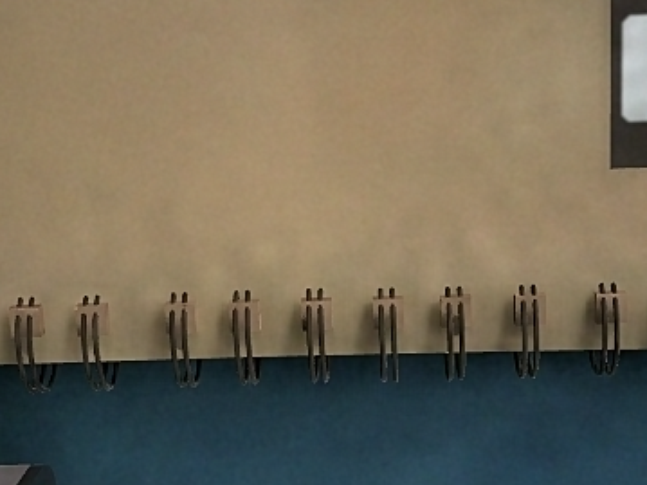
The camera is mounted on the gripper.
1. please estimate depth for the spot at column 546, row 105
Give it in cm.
Looks like 14.2 cm.
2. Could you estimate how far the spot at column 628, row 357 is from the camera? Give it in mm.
It's roughly 158 mm from the lens.
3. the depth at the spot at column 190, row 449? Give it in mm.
163 mm from the camera.
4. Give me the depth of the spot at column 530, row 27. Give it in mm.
It's 140 mm away.
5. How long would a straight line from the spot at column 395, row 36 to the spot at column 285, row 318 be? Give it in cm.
I'd say 3.6 cm.
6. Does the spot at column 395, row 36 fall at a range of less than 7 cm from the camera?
no
